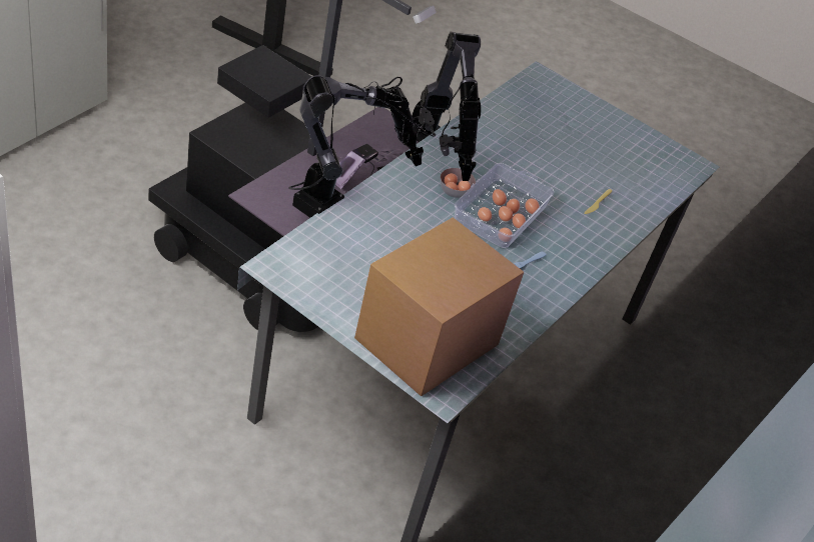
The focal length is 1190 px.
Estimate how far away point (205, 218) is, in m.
4.45
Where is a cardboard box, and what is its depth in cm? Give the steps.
Location: (419, 295)
Endpoints: (383, 362), (487, 244)
Apparent size = sqrt((487 - 383)^2 + (362 - 244)^2) = 157 px
Actual size: about 43.9 cm
Distance = focal length * actual size / apparent size = 1190 * 43.9 / 157 = 332.7 cm
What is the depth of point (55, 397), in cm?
411.3
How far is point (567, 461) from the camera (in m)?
4.18
